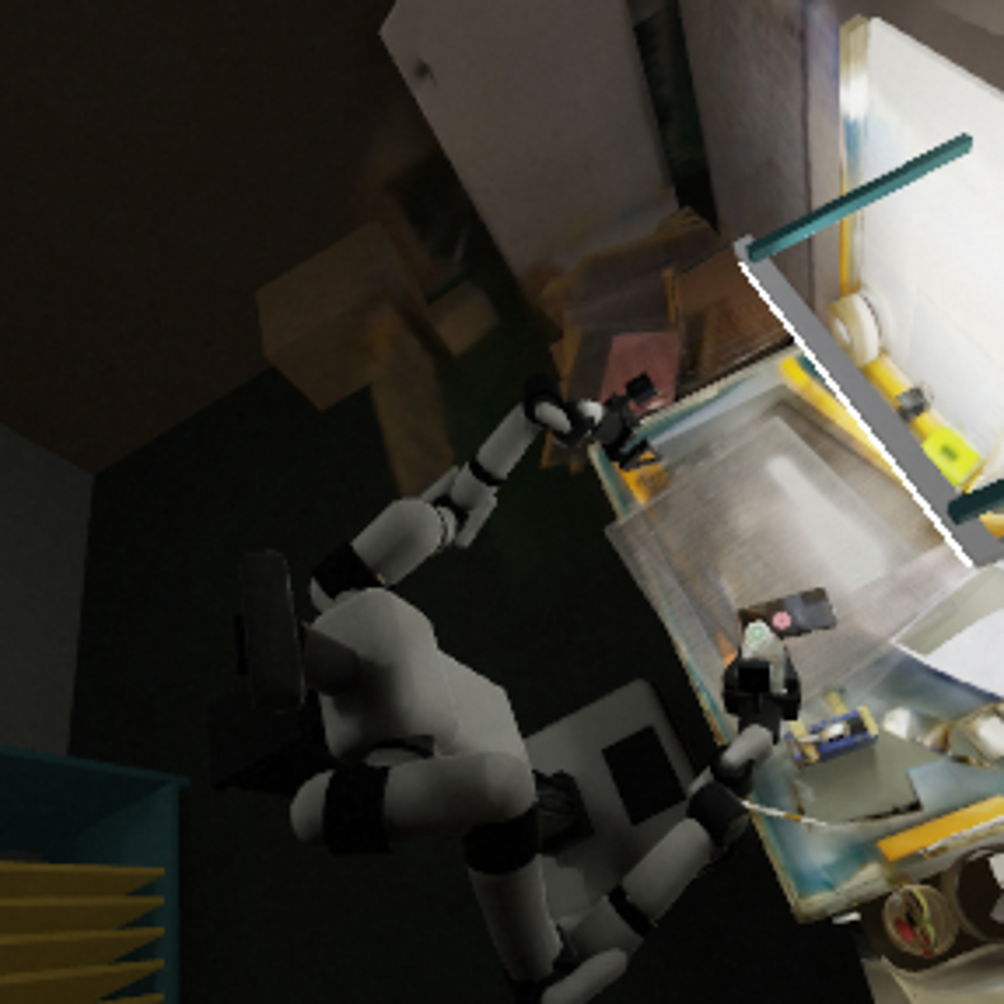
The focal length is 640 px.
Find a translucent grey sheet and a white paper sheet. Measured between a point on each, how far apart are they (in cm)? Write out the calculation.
Translucent grey sheet: at (795, 529), depth ≈ 118.7 cm
White paper sheet: at (988, 652), depth ≈ 98.9 cm
Offset across the image ≈ 30.7 cm
Depth offset = 118.7 - 98.9 = 19.8 cm
Straight-line distance = sqrt(offset across the image^2 + depth offset^2) = sqrt(30.7^2 + 19.8^2) = 36.5 cm
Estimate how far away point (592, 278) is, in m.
2.093
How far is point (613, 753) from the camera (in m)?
1.621
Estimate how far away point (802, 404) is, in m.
1.310
